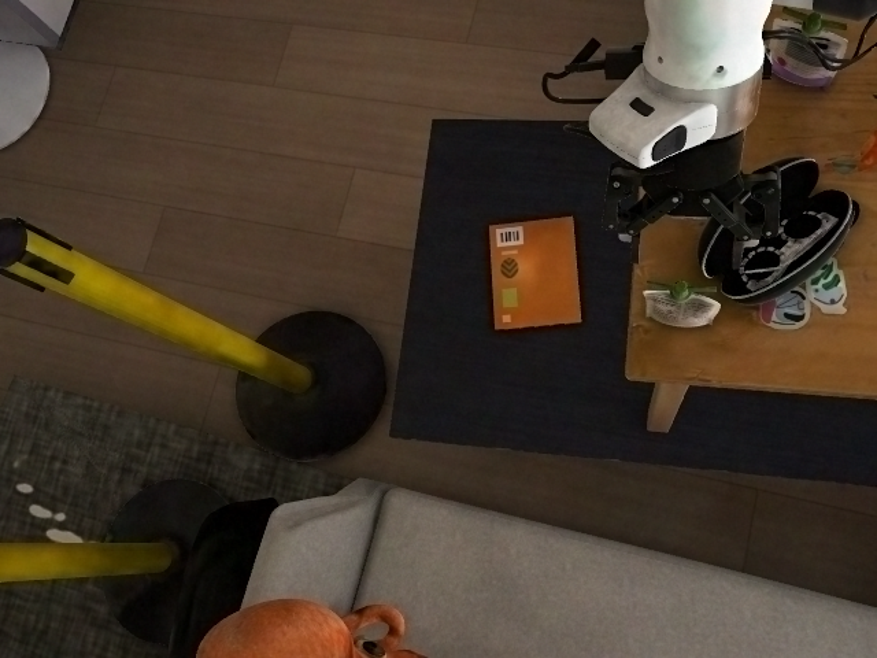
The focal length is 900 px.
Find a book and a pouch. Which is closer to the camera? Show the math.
Book: pixel (518, 272), depth: about 159.1 cm
Pouch: pixel (655, 305), depth: about 93.1 cm
Comparison: 93.1 < 159.1
Answer: pouch
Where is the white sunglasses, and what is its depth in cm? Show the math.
Location: (805, 237)
Opposite edges: (746, 282), (818, 213)
Size in pixels = sqrt((818 - 746)^2 + (282 - 213)^2) = 100 px
Physical size: about 10.9 cm
Depth = focal length * physical size / size in pixels = 900 * 10.9 / 100 = 98.1 cm
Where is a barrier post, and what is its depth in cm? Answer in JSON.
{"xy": [322, 374], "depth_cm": 199.4}
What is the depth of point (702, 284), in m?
0.985
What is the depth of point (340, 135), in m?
2.211
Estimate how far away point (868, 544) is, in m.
1.732
